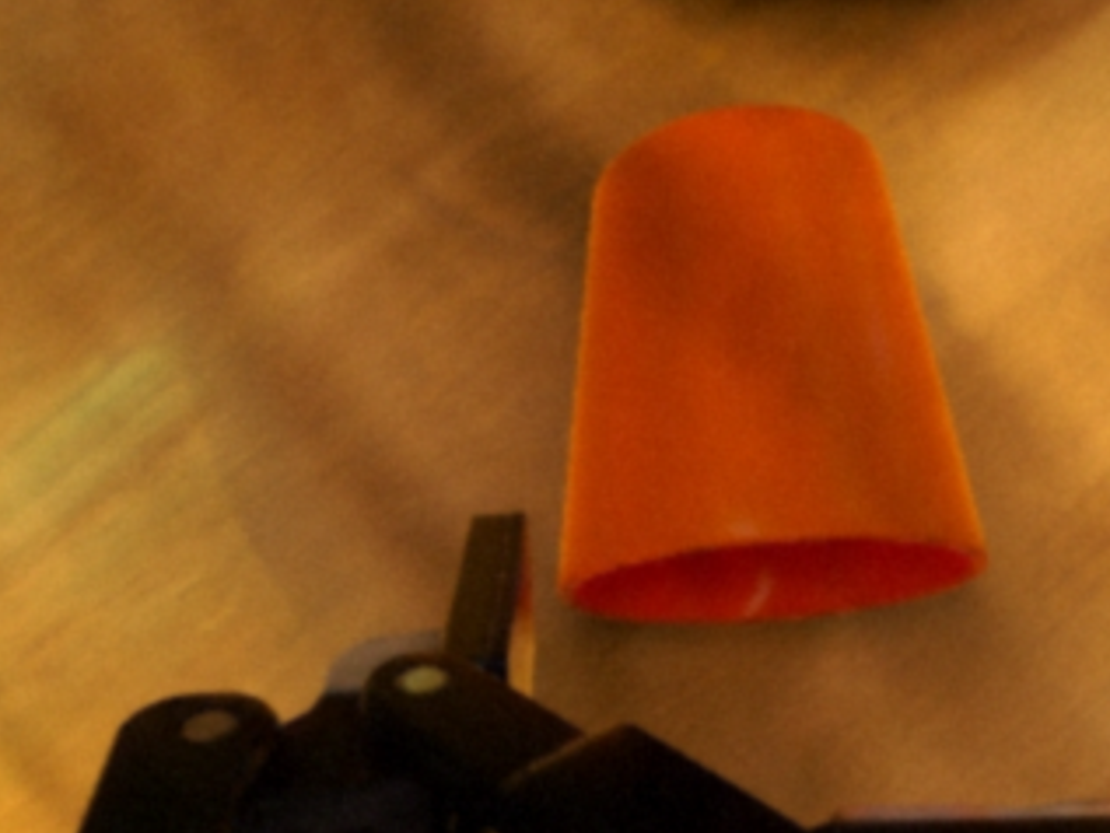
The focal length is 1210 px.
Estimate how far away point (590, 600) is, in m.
0.237
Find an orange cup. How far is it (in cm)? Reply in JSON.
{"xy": [803, 344], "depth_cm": 19.7}
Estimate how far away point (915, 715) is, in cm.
26.0
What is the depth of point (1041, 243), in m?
0.269
